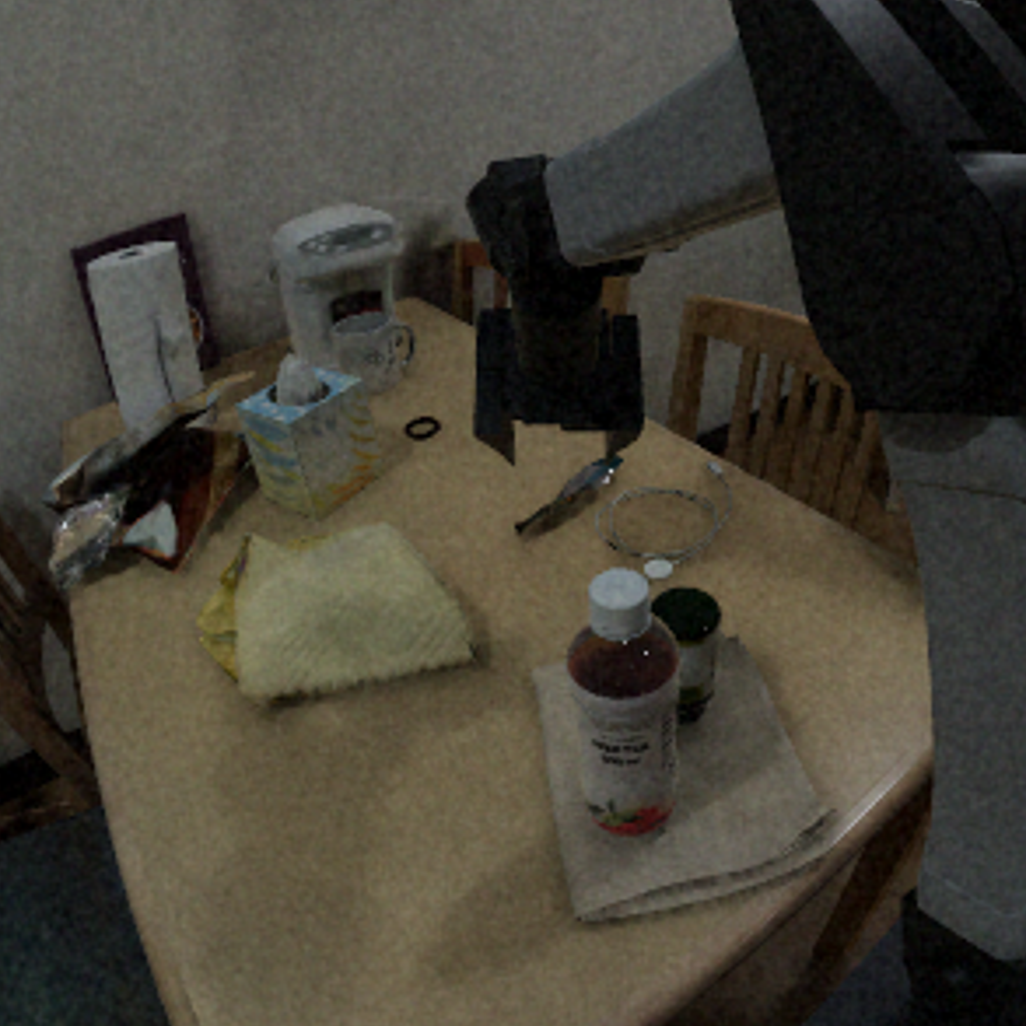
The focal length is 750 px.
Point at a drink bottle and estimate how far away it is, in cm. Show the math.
Position in the image: (611, 747)
Edges: (577, 724), (674, 724)
Apparent span = 674 - 577 = 97 px
Physical span ≈ 5.5 cm
Depth = focal length * physical span / apparent span = 750 * 5.5 / 97 = 42.5 cm
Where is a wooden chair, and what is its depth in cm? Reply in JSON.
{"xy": [33, 908], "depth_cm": 61.6}
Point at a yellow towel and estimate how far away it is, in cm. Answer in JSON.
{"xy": [362, 607], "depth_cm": 61.9}
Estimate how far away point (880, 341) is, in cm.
17.3
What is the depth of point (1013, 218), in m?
0.145
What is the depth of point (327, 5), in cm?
107.6
